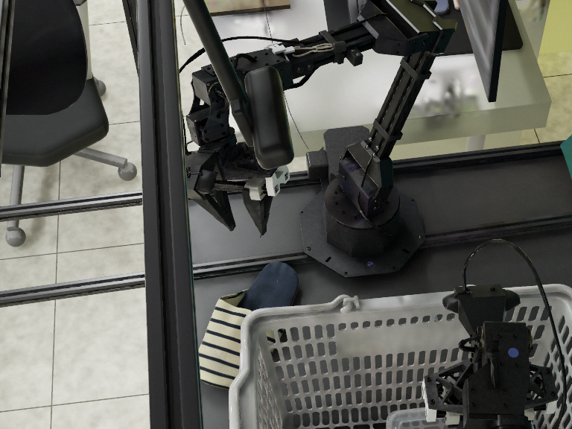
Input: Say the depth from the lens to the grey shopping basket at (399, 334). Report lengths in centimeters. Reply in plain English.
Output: The scene depth at the grey shopping basket at (399, 334) is 138 centimetres.
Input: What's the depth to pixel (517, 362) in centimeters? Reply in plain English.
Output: In this image, the depth of pixel (517, 362) is roughly 104 centimetres.
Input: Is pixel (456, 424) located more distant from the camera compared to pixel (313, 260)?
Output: No.
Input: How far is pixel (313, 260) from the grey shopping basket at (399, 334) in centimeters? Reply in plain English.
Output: Straight-line distance, pixel (313, 260) to the grey shopping basket at (399, 334): 34 centimetres.
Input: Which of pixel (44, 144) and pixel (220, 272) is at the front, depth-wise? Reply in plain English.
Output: Comparing pixel (44, 144) and pixel (220, 272), the smaller distance from the camera belongs to pixel (220, 272).
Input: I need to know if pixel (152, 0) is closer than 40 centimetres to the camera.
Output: No.
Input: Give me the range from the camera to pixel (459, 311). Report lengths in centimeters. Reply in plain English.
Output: Pixel (459, 311) has a depth from the camera of 118 centimetres.
